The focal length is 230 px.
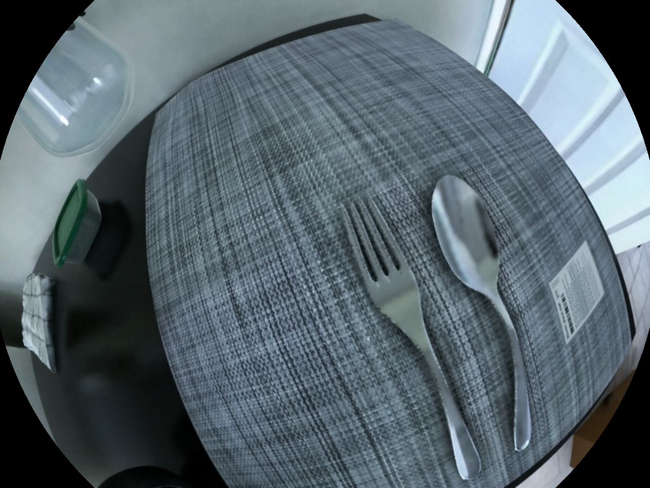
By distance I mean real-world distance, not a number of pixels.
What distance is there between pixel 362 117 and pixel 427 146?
4.8 centimetres

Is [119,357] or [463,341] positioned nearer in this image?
[463,341]

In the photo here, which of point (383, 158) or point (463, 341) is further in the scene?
point (383, 158)

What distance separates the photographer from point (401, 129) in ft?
0.437

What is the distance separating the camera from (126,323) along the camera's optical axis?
127mm

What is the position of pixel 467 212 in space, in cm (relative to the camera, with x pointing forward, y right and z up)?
(10.5, 7.5, 1.6)

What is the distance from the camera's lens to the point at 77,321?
0.139m

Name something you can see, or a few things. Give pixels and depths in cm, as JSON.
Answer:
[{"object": "silver fork", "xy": [405, 297], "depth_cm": 10.3}, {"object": "silver spoon", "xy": [458, 233], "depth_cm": 10.7}]

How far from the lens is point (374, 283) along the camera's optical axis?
4.19 inches

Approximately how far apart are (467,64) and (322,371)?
0.282 meters

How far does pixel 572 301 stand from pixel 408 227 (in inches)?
5.02

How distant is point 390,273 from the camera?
10.7 centimetres

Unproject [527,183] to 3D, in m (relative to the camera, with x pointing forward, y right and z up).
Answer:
(0.109, 0.136, 0.041)

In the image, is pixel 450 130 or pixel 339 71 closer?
pixel 450 130

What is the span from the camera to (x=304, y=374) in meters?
0.102

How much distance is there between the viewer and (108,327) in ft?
0.425

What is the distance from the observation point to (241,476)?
84 mm

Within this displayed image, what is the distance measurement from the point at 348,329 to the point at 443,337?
0.048 meters
